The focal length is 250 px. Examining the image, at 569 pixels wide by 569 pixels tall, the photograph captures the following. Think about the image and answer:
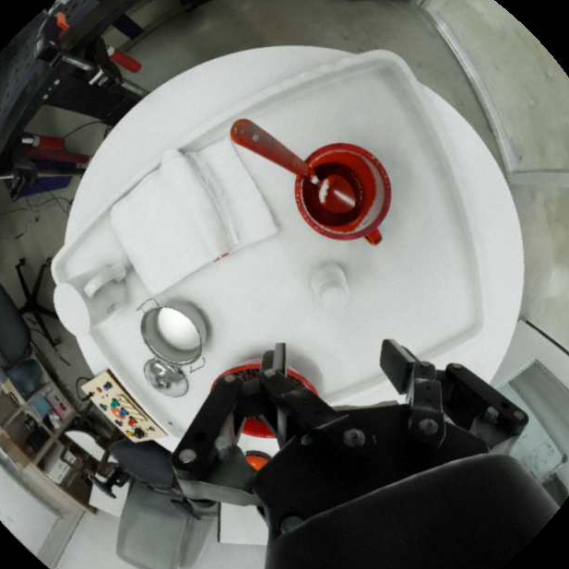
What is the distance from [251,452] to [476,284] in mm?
537

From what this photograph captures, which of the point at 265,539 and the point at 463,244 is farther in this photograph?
the point at 265,539

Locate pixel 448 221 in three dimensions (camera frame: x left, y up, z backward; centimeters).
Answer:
(-22.7, 8.6, -28.5)

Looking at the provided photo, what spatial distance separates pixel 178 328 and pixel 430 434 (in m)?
0.364

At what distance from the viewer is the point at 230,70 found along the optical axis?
239 millimetres

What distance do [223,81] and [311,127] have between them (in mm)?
137

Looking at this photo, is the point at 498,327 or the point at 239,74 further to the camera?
the point at 498,327

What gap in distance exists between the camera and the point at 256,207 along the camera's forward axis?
29.0cm

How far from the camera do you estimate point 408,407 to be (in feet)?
0.277

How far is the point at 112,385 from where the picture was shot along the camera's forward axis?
0.388 m

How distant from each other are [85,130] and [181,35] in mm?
723

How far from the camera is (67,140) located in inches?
34.54

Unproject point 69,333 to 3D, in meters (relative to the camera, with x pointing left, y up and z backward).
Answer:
(1.549, -0.352, -1.299)

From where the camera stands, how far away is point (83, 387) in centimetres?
40.5

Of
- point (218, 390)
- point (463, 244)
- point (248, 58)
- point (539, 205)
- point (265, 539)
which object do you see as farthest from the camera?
point (539, 205)

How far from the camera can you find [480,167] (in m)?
0.261

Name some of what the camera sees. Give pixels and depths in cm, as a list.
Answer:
- white container (335, 280): 26.2 cm
- white folded cloth (175, 245): 29.6 cm
- office chair (144, 506): 88.6 cm
- red utensil (243, 134): 13.5 cm
- desk chair (5, 333): 78.5 cm

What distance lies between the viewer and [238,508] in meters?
0.931
